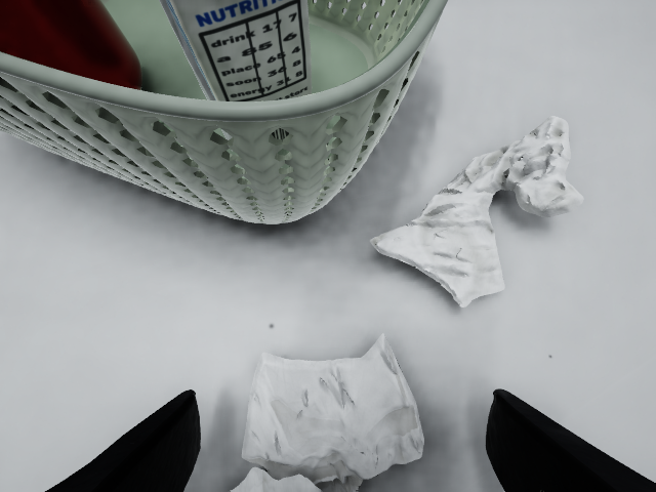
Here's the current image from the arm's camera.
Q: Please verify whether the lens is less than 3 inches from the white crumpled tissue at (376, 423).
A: no
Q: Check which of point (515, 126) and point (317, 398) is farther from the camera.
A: point (515, 126)
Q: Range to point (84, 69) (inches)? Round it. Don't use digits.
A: four inches
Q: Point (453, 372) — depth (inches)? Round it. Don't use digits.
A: five inches
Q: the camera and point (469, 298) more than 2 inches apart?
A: yes
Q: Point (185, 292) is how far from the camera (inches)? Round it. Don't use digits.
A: five inches
